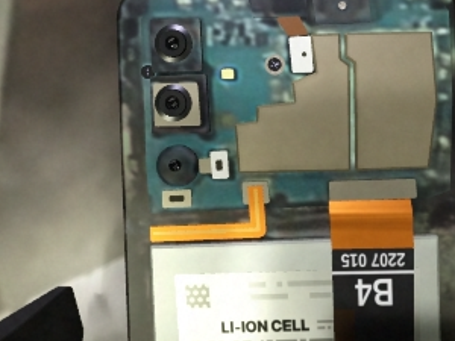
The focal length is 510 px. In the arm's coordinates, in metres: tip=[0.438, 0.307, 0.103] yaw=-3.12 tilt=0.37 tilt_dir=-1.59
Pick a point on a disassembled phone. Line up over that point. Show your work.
Disassembled phone: pixel (257, 234)
Where the gripper would land: (311, 299)
Error right in the picture ≈ -0.012 m
Error up in the picture ≈ 0.015 m
Picture right, in the arm's axes = (cos(yaw), sin(yaw)) = (cos(-3.12), sin(-3.12)) = (-1.000, -0.022)
Picture up, in the arm's axes = (-sin(yaw), cos(yaw)) = (0.022, -1.000)
Move = error right · picture right + error up · picture up = -0.012 · (-1.000, -0.022) + 0.015 · (0.022, -1.000) = (0.012, -0.015) m
Target = tip + move = (0.438, 0.307) + (0.012, -0.015) = (0.450, 0.292) m
Distance to move = √(0.012² + (-0.015)²) = 0.019 m
Lined up before the move (within 0.02 m)? 0.019 < 0.02, so yes
